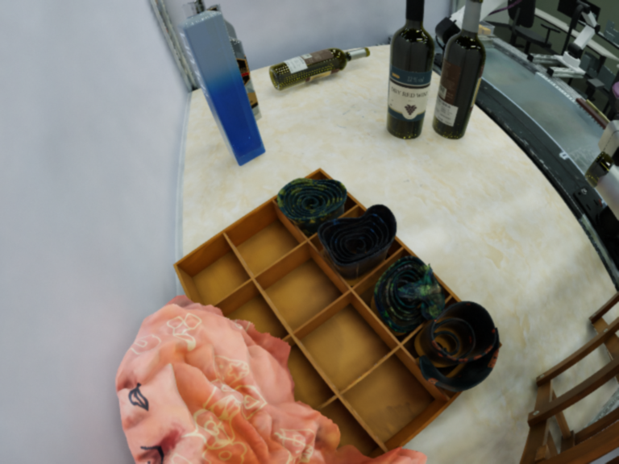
Q: Work out how far the dark wine bottle at [408, 63] is from the camera's viewpoint. Give it in centimeters. Leave out the unit.
A: 35.0
Q: need distance the green rolled necktie at [392, 314] to the dark wine bottle at [408, 63]
Give it in centimeters. Leave out the unit.
A: 36.6
Q: When you look at this picture and think about how far things are from the camera, which would you say is nearer, the green rolled necktie at [392, 314] or pixel [221, 147]?
A: green rolled necktie at [392, 314]
Q: Would you say pixel [231, 283] or pixel [417, 424] is farther from the camera?
A: pixel [231, 283]
Q: please estimate depth for the brown wooden wine rack at [546, 399]
Give it in centimeters. Leave out the unit.
A: 17.9
Q: Is it pixel [546, 281] or pixel [176, 34] that's farther from the camera?
A: pixel [176, 34]
Q: Give me the depth of pixel [429, 399]. Give it in centimeters. Leave out the unit.
A: 25.7
Q: Work out how far pixel [504, 188] is from the camera's viewpoint. Give it in centimeters. Leave out the unit.
A: 40.2
